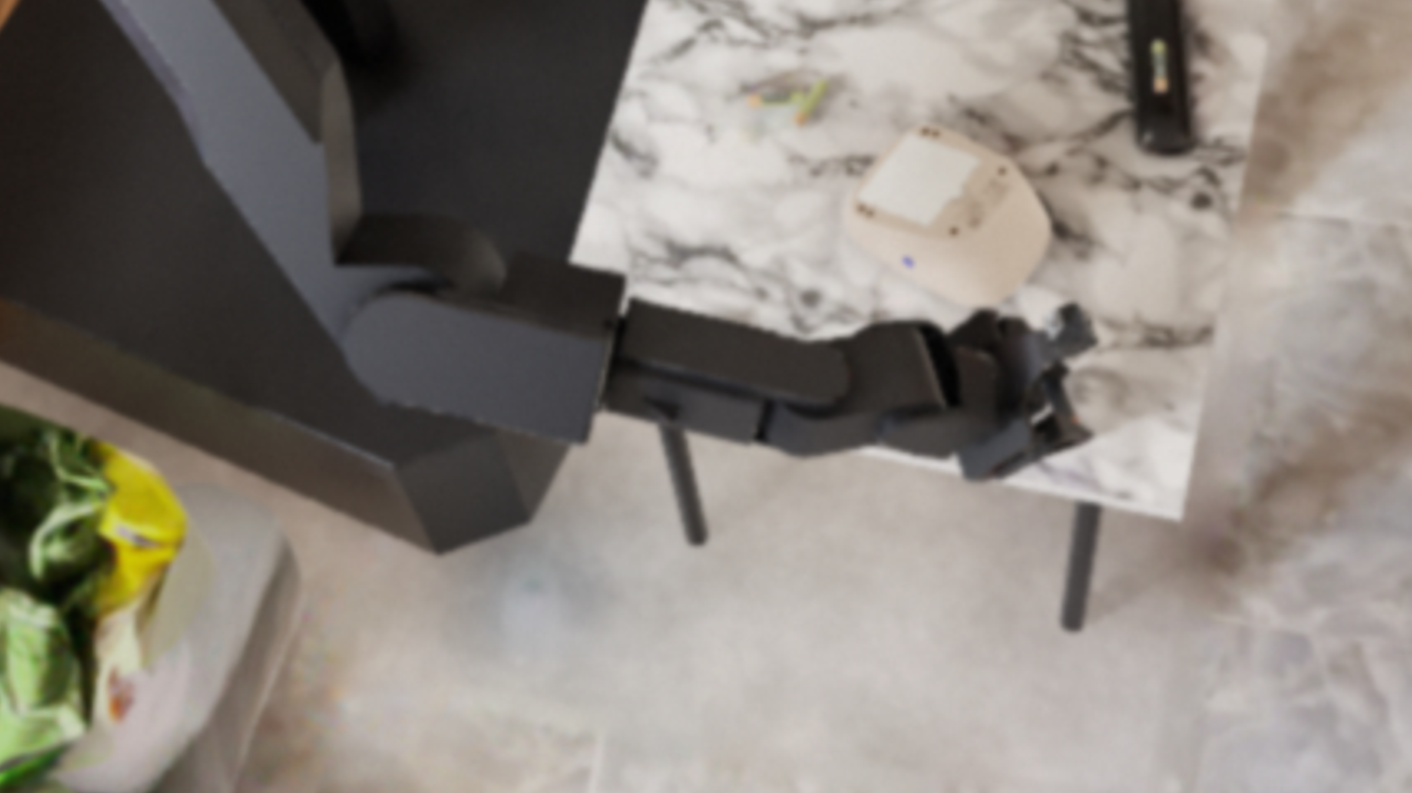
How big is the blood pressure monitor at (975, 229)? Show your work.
Actual span ≈ 14.0 cm
Opposite edges: (873, 164), (1034, 266)
Apparent span = √((1034 - 873)² + (266 - 164)²) = 191 px
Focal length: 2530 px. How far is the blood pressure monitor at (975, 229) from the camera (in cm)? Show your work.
Depth = focal length · actual span / apparent span = 2530 · 14.0 / 191 = 185.4 cm
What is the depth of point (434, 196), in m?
2.17
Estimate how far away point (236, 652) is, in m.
2.13
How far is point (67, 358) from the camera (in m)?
2.26
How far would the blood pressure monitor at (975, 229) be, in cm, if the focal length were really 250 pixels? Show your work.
Depth = focal length · actual span / apparent span = 250 · 14.0 / 191 = 18.3 cm
